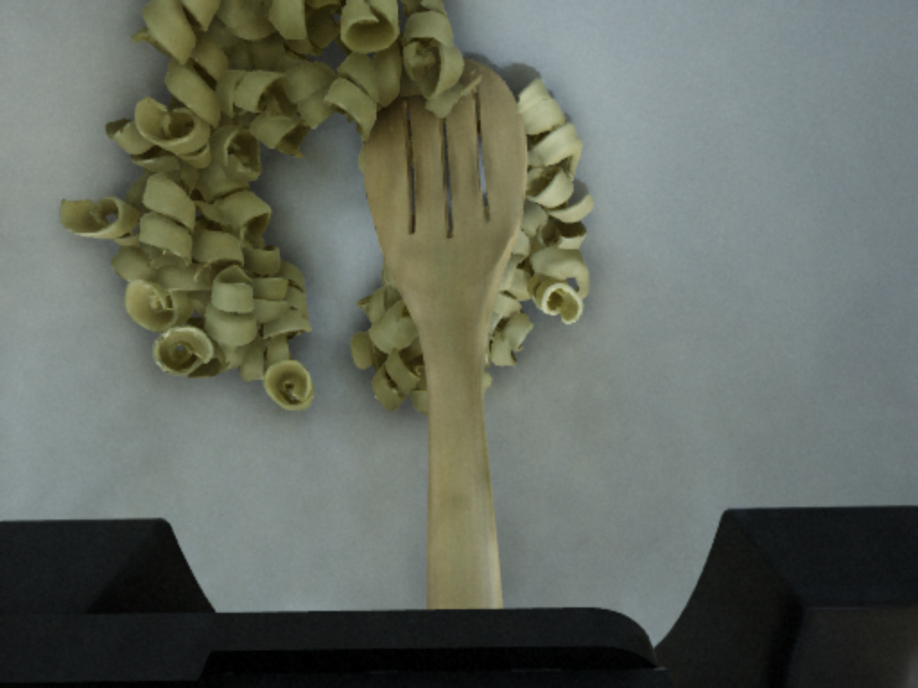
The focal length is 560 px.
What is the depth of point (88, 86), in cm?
18.7
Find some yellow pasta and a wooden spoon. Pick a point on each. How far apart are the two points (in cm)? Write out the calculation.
Yellow pasta: at (194, 142), depth ≈ 20.1 cm
Wooden spoon: at (461, 287), depth ≈ 18.7 cm
Difference in the image plane ≈ 11.0 cm
Depth difference = 20.1 - 18.7 = 1.4 cm
Distance = √(difference in the image plane² + depth difference²) = √(11.0² + 1.4²) = 11.1 cm
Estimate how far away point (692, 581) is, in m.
0.155
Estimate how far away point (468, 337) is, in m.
0.181
